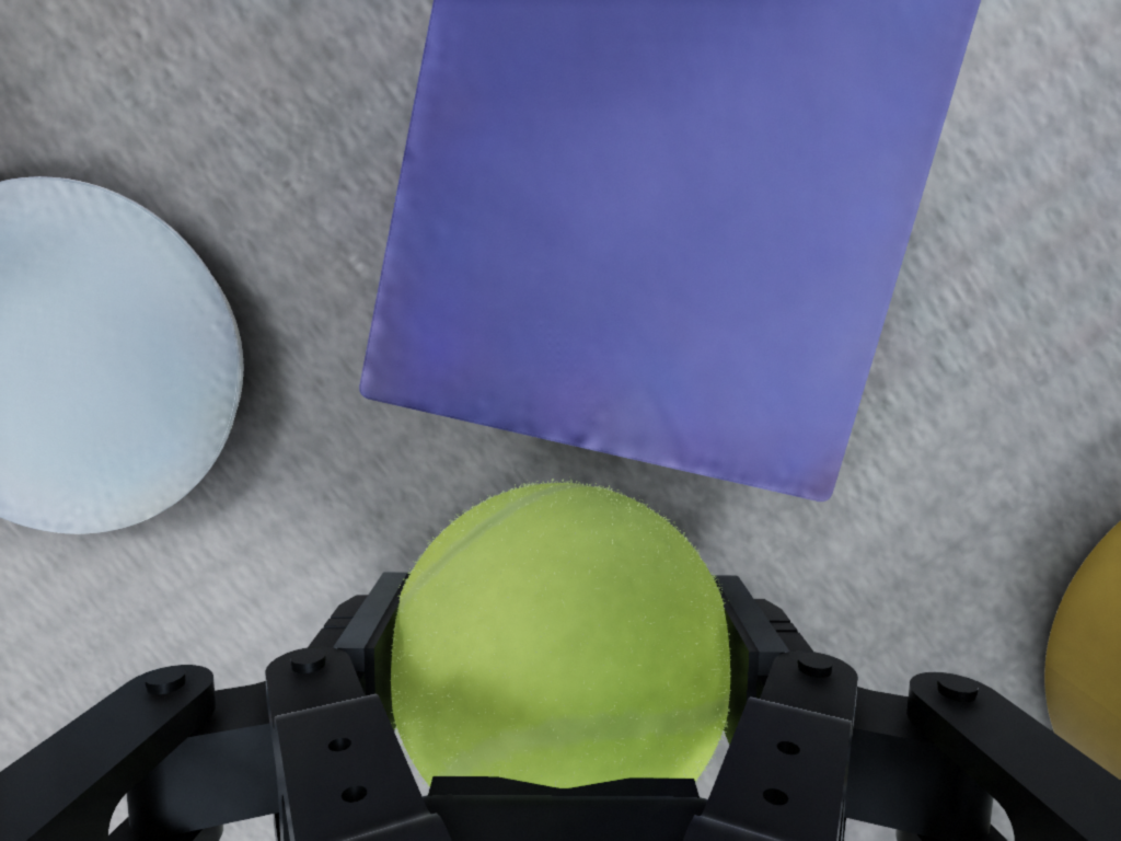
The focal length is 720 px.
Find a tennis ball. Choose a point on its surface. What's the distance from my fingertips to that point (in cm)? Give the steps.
Where the fingertips would meet: at (560, 621), depth ≈ 15.1 cm
Tennis ball: at (552, 595), depth ≈ 11.3 cm
Forward = object depth - fingertip depth = 11.3 - 15.1 = -3.8 cm
Right of the fingertips ≈ -0.1 cm
Down from the fingertips ≈ -1.5 cm
Distance = √(forward² + right² + down²) = √((-3.8)² + (-0.1)² + (-1.5)²) = 4.1 cm
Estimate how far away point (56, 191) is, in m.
0.150
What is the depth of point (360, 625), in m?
0.123
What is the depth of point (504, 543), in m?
0.121
